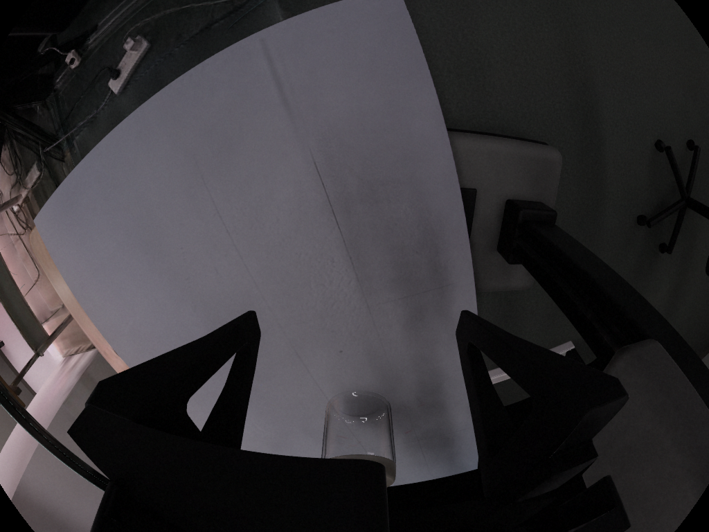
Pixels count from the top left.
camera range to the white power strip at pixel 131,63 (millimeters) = 586
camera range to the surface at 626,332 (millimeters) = 276
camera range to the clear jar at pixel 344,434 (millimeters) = 268
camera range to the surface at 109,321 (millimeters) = 287
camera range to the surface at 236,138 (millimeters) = 188
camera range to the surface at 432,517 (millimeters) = 60
